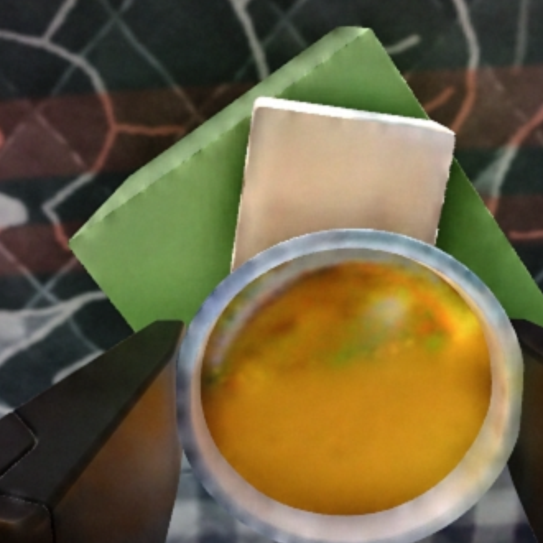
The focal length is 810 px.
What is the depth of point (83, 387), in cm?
8.1
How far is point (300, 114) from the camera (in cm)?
11.6
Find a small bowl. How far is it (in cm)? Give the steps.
Position in the image: (278, 422)
Opposite edges: (176, 390), (522, 390)
Size in the image = 522 - 176 = 346 px
Physical size: about 4.1 cm
Distance from the camera = focal length * physical size / size in the image = 810 * 4.1 / 346 = 9.6 cm
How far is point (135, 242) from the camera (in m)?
0.134
